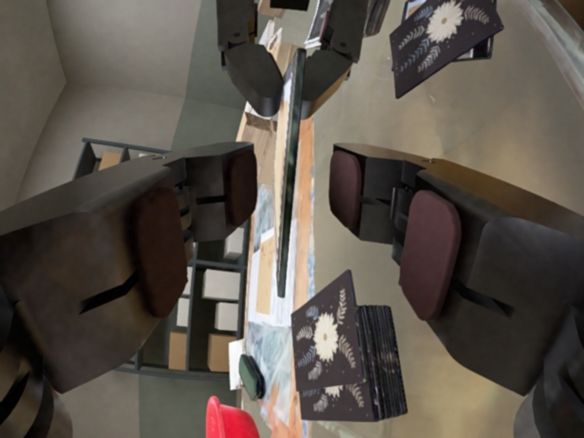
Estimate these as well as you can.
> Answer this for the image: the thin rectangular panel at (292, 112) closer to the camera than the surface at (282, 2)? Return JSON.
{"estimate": true}
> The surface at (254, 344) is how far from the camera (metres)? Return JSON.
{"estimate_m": 0.79}
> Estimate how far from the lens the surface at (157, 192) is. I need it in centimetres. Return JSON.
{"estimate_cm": 6}
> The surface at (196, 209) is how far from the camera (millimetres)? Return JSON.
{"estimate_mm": 106}
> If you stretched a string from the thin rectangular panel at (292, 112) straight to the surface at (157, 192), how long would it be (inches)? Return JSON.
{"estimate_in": 3}
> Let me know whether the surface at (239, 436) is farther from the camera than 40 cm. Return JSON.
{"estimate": true}
